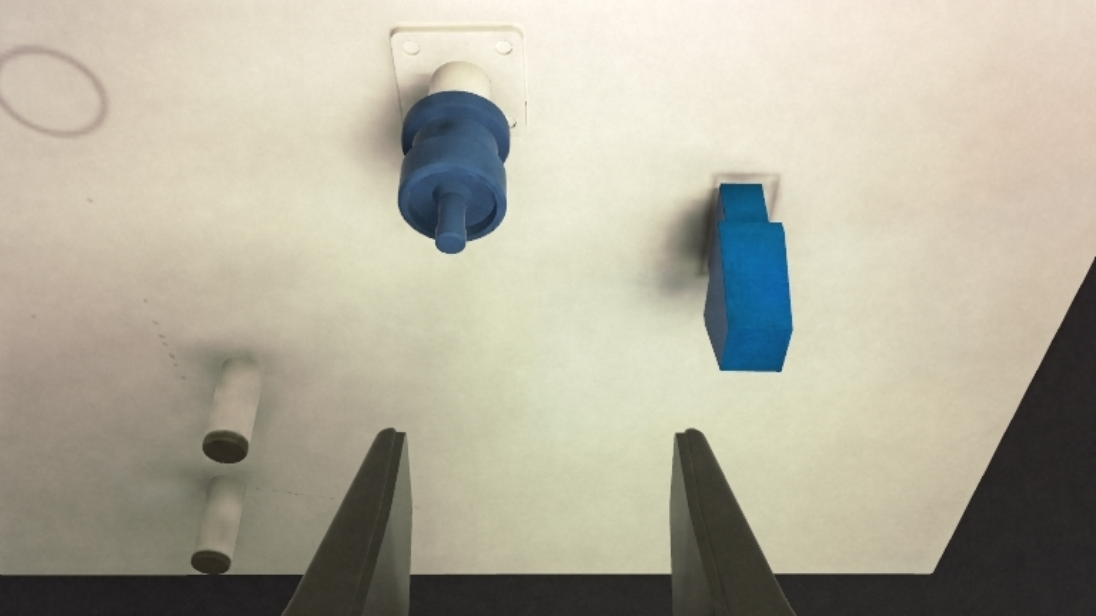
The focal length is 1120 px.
1. Between the small blue block located at (744, 253) and the blue grooved cylinder located at (441, 166), which is further from where the shot was taken? Answer in a sentence.
The small blue block is the farther one.
2. Teleop here, how wide is the blue grooved cylinder located at (441, 166) so I can set the jaws? Tell me briefly.
Approximately 13 mm.
3. how far the blue grooved cylinder located at (441, 166) from the small blue block located at (744, 253)
Tell me briefly.
Somewhere around 49 mm.
4. The length of the small blue block located at (744, 253) is what? Tell me briefly.
Roughly 29 mm at its longest.
